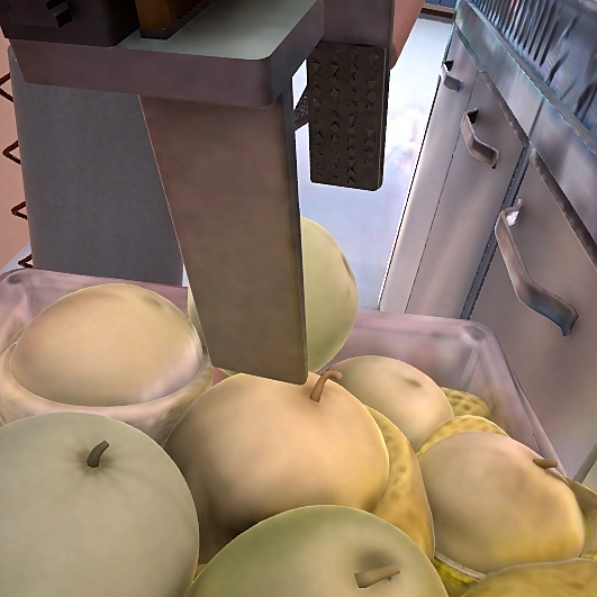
Is the spot at pixel (18, 379) further away from the camera than the spot at pixel (416, 584)? Answer: Yes.
Does the spot at pixel (62, 376) appear closer to the camera than the spot at pixel (228, 235) in this picture? Answer: No.
The spot at pixel (238, 1) or the spot at pixel (42, 518): which one is farther away from the camera? Answer: The spot at pixel (42, 518) is farther.
What is the Euclidean distance between the spot at pixel (62, 376) and the spot at pixel (42, 518)? Answer: Looks like 0.094 metres.
Give me the range from the camera to the spot at pixel (494, 259). Answer: Close to 0.752 metres.
Between the spot at pixel (494, 259) and the spot at pixel (18, 379), what's the distance? Answer: Best guess: 0.605 metres.
What's the as-the-crow-flies distance from the spot at pixel (238, 1) to the spot at pixel (228, 235)? Answer: Approximately 0.045 metres.
